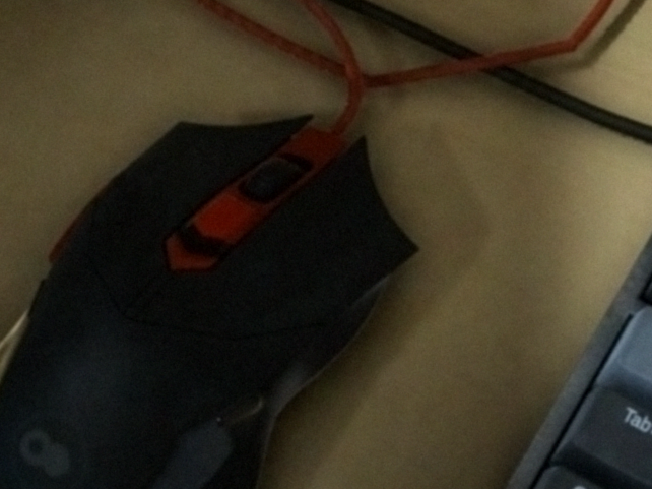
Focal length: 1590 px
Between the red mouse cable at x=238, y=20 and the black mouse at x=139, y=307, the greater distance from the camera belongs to the red mouse cable.
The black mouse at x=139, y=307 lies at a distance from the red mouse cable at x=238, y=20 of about 11 cm.
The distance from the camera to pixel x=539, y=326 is 37 cm.
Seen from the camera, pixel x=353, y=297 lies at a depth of 34 cm.
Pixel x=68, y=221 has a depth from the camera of 39 cm.
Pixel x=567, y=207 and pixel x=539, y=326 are 3 cm apart.
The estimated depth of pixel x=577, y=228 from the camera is 38 cm.
